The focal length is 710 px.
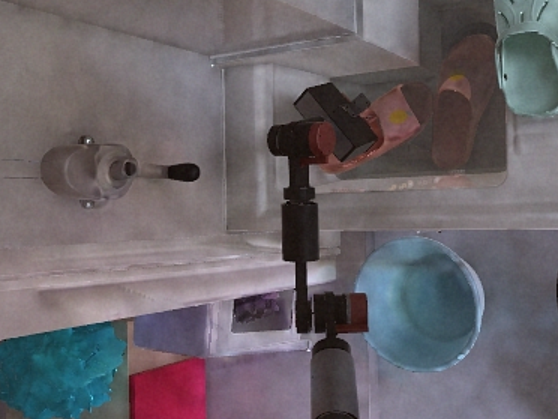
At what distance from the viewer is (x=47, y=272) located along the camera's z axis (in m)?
1.361

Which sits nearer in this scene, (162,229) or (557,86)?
(557,86)

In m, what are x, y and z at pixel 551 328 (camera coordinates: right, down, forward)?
(0.773, 0.336, 2.011)

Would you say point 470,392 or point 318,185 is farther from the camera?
point 470,392

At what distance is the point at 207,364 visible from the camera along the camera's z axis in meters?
2.612

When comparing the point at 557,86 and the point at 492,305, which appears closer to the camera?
the point at 557,86

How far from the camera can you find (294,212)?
110.8 centimetres

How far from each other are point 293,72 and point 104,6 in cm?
46.1

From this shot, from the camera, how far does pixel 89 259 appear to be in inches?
56.36

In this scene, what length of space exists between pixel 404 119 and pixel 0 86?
716 mm

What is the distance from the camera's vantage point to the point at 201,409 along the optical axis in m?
2.595

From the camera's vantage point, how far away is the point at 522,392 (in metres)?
2.058

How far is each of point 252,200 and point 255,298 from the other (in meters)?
0.997

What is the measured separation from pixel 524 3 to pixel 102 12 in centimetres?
63.0

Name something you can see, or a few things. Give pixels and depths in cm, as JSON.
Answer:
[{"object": "light blue basin", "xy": [402, 317], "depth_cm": 222.7}]

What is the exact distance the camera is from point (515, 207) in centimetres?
110.0

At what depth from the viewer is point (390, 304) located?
2.211 meters

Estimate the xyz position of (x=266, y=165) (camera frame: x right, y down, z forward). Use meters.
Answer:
(-0.023, -0.083, 1.361)
